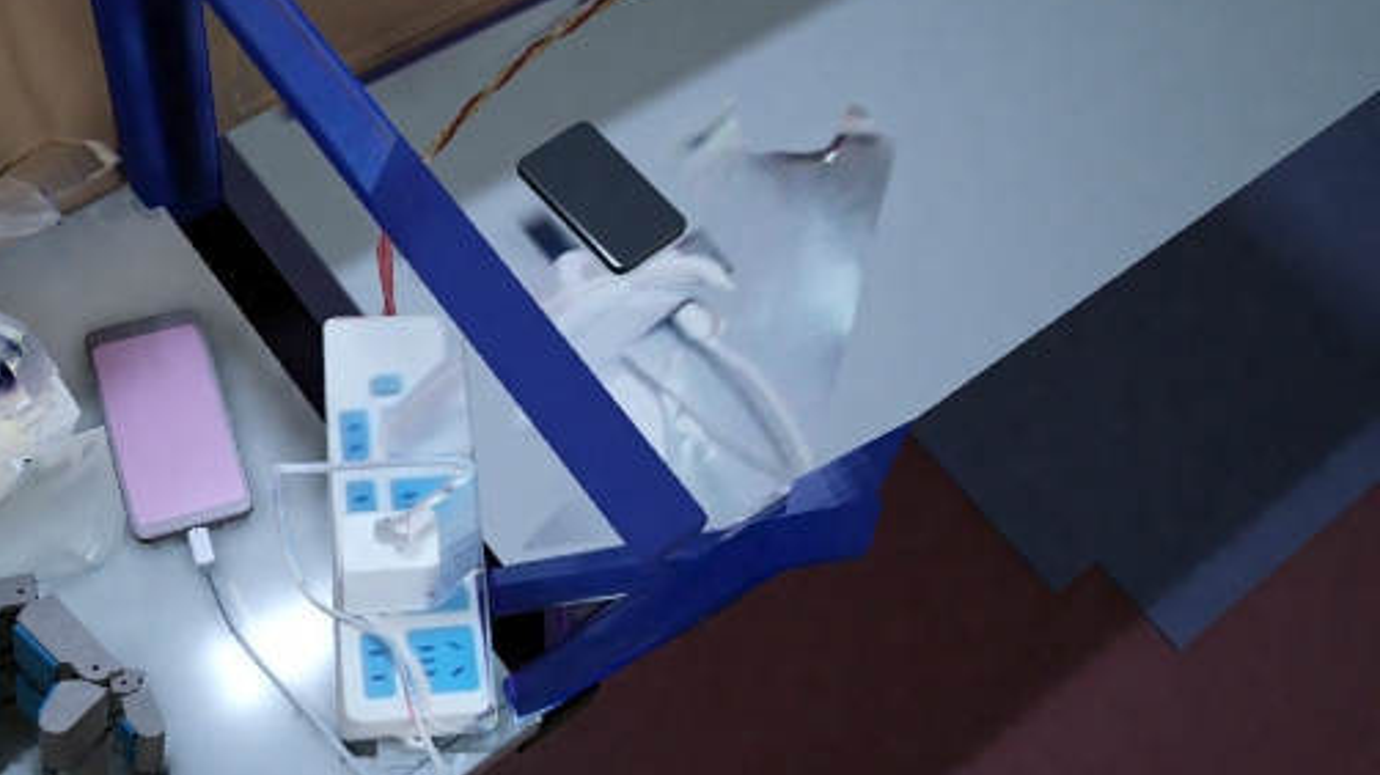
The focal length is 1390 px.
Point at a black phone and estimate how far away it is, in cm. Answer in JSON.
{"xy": [575, 174], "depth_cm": 85.5}
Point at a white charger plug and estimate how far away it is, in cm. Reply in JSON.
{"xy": [375, 589], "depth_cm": 66.7}
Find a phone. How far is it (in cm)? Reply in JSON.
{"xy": [155, 460], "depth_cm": 74.6}
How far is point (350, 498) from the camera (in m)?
0.73
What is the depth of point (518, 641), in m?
0.77
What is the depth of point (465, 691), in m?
0.69
